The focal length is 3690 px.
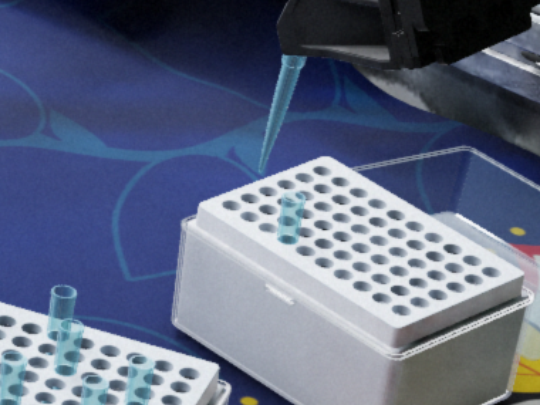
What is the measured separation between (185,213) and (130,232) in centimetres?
3.2

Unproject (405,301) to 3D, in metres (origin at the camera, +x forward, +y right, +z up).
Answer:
(1.437, 0.053, -0.039)

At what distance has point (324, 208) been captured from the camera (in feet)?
4.915

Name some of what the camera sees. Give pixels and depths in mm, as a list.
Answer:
- white pipette tip holder (468,263): 1477 mm

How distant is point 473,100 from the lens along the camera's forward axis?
1686mm

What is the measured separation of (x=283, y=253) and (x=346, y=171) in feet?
0.256

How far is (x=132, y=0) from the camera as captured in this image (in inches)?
67.80

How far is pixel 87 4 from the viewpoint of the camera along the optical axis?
172.9cm

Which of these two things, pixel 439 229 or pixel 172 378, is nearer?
pixel 172 378

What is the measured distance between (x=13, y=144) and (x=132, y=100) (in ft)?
0.246

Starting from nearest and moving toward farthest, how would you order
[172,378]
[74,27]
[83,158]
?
[172,378], [83,158], [74,27]

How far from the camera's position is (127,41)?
1722 mm

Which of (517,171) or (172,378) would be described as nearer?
(172,378)

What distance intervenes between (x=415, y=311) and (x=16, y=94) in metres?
0.305

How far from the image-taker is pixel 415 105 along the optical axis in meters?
1.706

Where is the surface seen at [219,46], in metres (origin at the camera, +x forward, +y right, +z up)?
(1.718, -0.023, 0.073)

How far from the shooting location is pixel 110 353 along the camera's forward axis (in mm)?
1381

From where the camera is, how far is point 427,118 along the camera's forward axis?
66.65 inches
